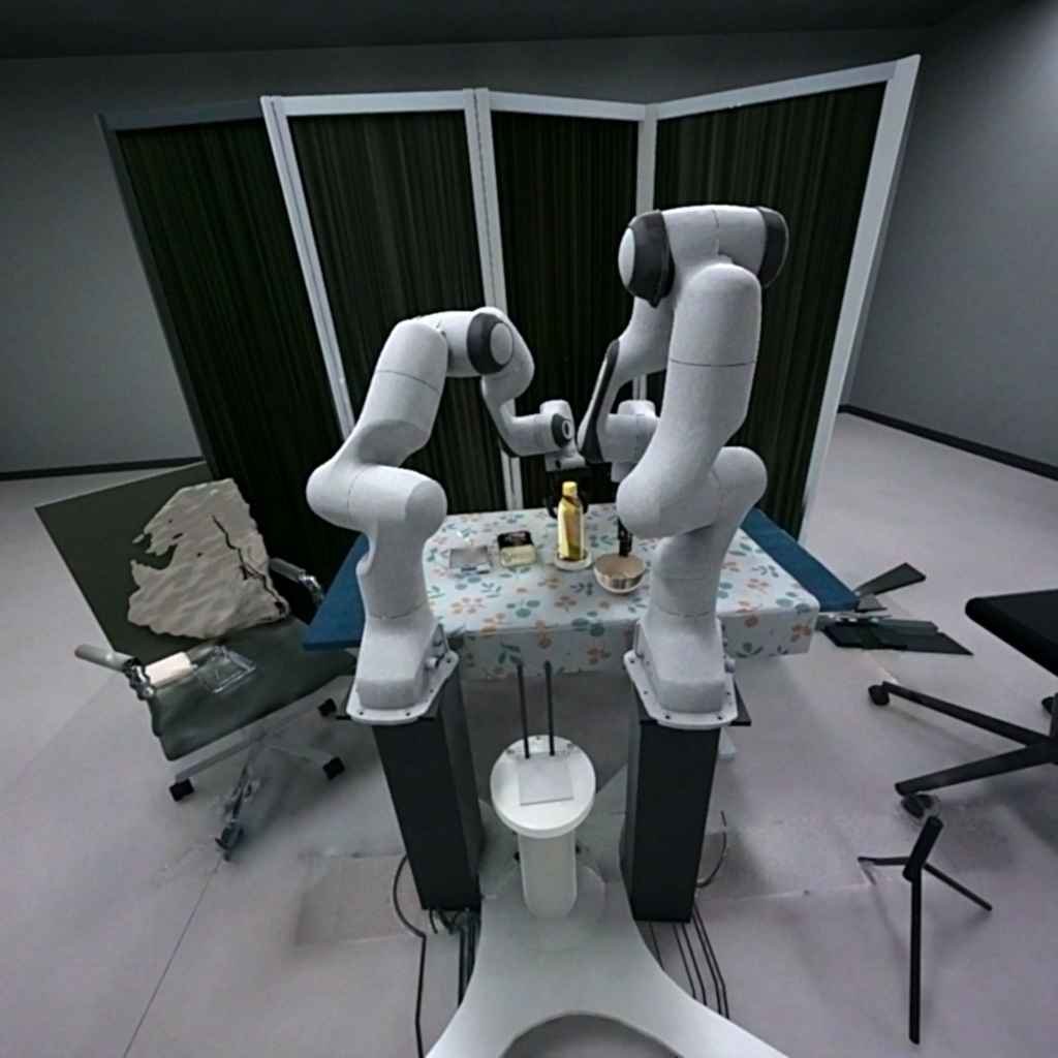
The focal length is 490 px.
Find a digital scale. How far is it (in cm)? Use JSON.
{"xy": [461, 557], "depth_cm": 126.2}
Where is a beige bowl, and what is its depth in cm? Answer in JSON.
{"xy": [614, 565], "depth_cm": 116.1}
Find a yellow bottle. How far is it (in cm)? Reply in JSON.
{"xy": [572, 541], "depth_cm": 119.2}
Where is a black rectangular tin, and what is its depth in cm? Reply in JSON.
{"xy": [515, 552], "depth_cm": 122.3}
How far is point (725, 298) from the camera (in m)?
0.577
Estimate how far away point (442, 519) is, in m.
0.750
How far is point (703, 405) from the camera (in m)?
0.632
